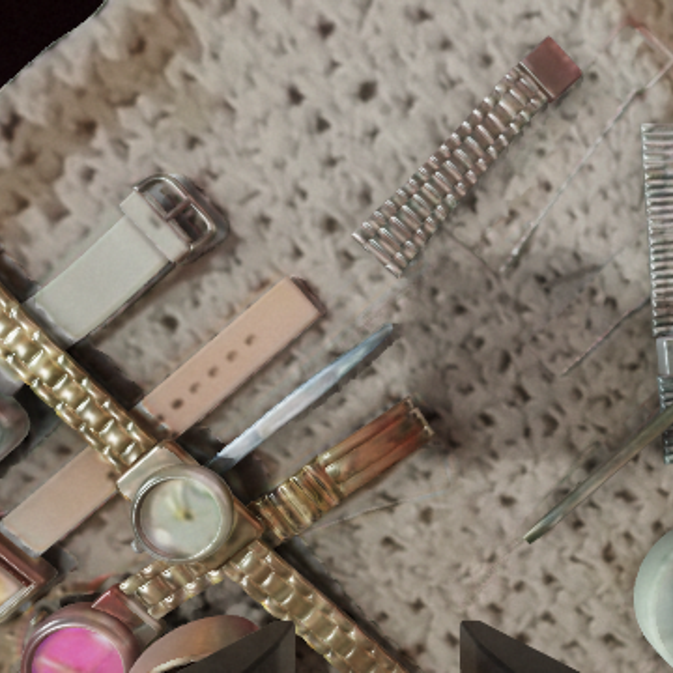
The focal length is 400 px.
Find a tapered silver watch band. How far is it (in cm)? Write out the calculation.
Position in the image: (423, 208)
Edges: (373, 257), (567, 54)
Size in the image = sqrt((567 - 373)^2 + (257 - 54)^2) = 281 px
Real size: about 8.7 cm
Distance = focal length * real size / size in the image = 400 * 8.7 / 281 = 12.4 cm
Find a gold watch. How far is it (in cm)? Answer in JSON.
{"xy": [199, 515], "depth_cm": 12.4}
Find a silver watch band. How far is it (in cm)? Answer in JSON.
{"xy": [664, 146], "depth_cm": 13.0}
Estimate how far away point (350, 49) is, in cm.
12.8
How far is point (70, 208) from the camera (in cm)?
12.8
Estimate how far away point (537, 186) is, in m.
0.133
